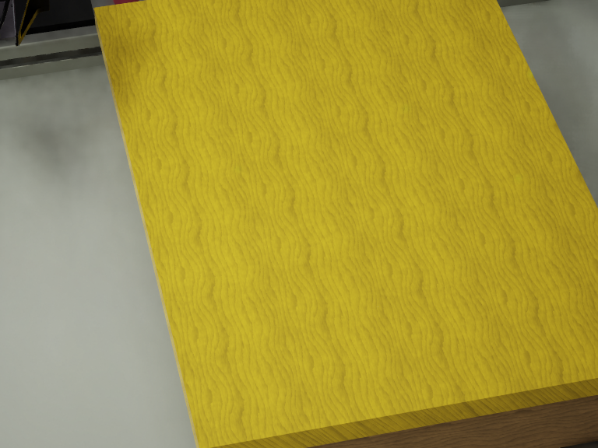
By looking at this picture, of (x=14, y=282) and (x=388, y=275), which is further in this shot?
(x=14, y=282)

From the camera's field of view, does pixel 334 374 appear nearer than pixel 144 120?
Yes

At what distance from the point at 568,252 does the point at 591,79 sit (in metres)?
0.354

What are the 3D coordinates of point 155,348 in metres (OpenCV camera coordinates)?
(-0.119, 0.103, 1.576)

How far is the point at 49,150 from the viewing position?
175.1 cm

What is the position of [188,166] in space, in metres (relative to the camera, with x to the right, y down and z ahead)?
(-0.092, -0.048, 1.583)

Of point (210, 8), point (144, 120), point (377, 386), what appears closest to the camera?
point (377, 386)

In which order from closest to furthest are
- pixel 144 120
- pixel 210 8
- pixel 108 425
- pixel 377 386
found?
pixel 377 386
pixel 108 425
pixel 144 120
pixel 210 8

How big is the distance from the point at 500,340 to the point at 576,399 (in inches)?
3.06

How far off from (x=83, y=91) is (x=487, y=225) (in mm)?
470

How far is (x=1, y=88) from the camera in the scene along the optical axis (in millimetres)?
1814

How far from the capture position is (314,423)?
1.385 m

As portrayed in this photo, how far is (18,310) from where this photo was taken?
5.275 feet

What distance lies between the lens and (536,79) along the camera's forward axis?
5.962ft

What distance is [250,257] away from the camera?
150.7 cm

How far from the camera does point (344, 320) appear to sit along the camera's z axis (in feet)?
4.783

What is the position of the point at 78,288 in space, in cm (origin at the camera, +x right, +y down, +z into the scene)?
(-18.8, 5.5, 162.6)

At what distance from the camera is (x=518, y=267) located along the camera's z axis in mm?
1496

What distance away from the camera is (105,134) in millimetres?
1766

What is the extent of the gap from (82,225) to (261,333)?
29.4 centimetres

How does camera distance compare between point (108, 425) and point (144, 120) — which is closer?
point (108, 425)

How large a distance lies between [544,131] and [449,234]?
0.150m

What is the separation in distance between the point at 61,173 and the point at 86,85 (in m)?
0.123
